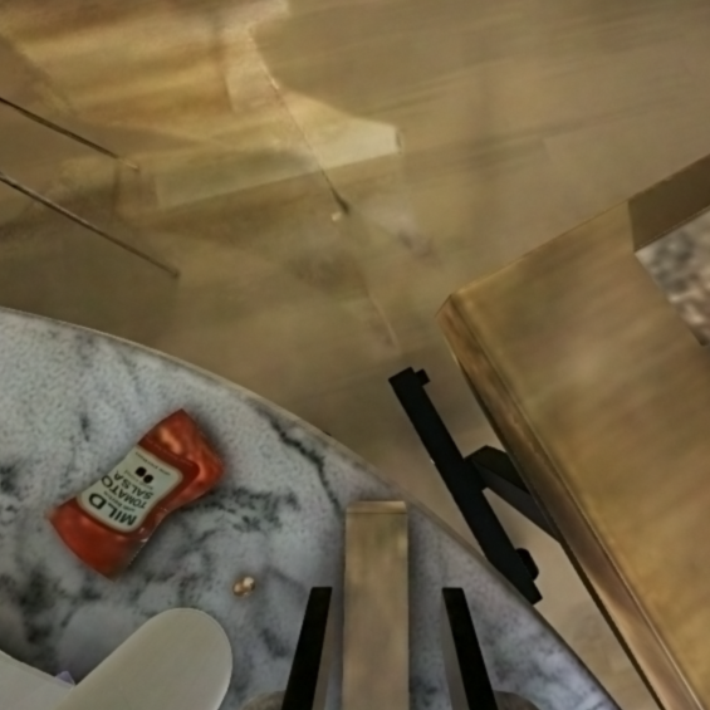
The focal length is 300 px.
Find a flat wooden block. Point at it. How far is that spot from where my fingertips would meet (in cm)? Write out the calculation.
Where the fingertips would meet: pixel (385, 604), depth ≈ 10.4 cm
Flat wooden block: pixel (377, 572), depth ≈ 12.0 cm
Ahead = object depth - fingertip depth = 12.0 - 10.4 = 1.6 cm
Right of the fingertips ≈ -0.3 cm
Down from the fingertips ≈ 0.0 cm
Total distance = √(ahead² + right² + down²) = √(1.6² + (-0.3)² + 0.0²) = 1.6 cm
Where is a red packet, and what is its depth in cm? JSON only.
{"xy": [123, 497], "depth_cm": 12.8}
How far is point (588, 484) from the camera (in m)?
0.089
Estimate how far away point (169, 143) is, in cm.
101.1
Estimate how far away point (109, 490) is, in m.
0.130
